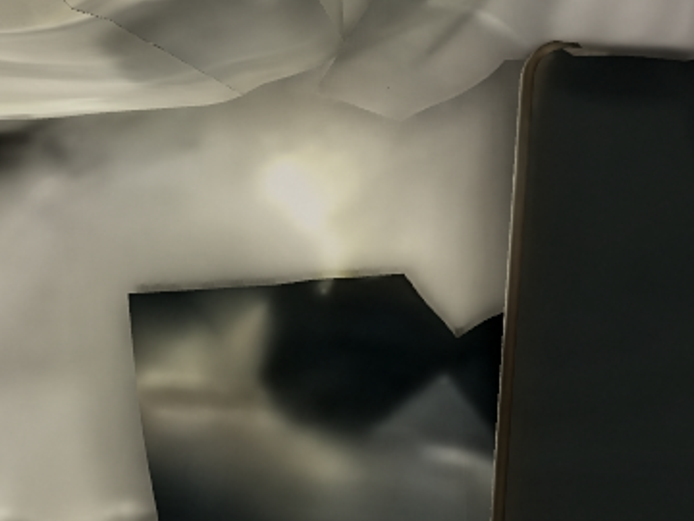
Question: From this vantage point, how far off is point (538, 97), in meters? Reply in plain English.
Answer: From where the picture was taken, point (538, 97) is about 0.292 m away.

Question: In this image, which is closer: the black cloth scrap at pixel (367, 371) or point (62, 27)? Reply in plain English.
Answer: Of the black cloth scrap at pixel (367, 371) and point (62, 27), the shallower in depth is point (62, 27).

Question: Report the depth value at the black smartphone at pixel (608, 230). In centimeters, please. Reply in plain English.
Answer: In camera coordinates, the black smartphone at pixel (608, 230) has a depth of 29.1 cm.

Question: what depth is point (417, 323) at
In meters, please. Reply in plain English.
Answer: Point (417, 323) has a depth from the camera of 0.311 m.

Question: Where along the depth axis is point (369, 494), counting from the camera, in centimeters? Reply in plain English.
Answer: Point (369, 494) lies at roughly 31.0 cm from the camera.

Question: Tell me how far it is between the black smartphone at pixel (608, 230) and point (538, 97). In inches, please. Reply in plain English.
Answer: The real-world distance between the black smartphone at pixel (608, 230) and point (538, 97) is approximately 1.5 in.

